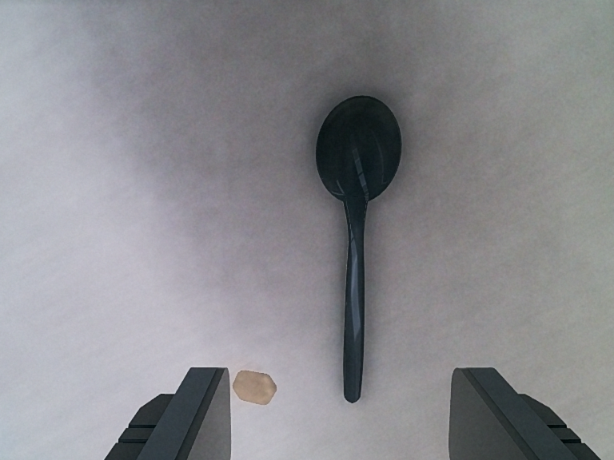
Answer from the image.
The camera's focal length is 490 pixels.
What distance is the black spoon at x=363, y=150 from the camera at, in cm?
17.4 centimetres.
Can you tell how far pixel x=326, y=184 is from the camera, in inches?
6.8 inches.
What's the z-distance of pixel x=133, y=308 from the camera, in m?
0.190 metres.
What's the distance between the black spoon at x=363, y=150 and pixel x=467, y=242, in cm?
5.4 centimetres.
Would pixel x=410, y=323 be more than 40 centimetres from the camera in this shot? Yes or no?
No.
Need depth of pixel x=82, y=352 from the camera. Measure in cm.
19.4 centimetres.
